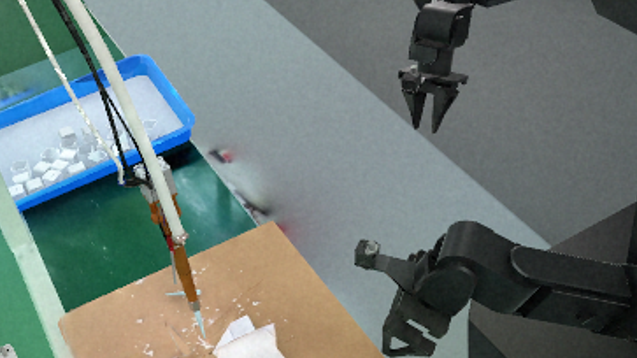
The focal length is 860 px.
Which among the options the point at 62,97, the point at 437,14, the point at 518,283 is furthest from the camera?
the point at 62,97

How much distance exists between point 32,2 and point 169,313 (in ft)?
4.010

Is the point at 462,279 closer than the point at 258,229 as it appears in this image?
Yes

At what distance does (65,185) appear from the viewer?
156.0 cm

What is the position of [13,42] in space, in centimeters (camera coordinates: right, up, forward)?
(-74.3, 33.1, 206.0)

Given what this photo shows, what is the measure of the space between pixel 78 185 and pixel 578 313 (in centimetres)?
96.9

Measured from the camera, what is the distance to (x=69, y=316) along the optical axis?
1.341 m

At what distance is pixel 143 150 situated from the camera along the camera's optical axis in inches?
39.53

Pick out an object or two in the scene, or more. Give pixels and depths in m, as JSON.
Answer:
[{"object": "white paper tissue", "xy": [258, 353], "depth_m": 1.243}]

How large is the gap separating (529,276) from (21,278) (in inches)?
34.99

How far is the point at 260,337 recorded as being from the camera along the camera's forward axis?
1.264m

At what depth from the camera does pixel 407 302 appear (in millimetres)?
1014

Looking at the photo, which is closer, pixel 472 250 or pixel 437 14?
pixel 472 250

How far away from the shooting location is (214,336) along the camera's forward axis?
4.206 ft

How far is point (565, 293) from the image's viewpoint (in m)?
0.958

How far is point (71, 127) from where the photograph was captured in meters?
1.699

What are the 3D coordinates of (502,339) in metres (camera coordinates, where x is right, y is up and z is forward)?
(0.390, -0.341, 1.837)

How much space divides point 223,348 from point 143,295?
0.613 ft
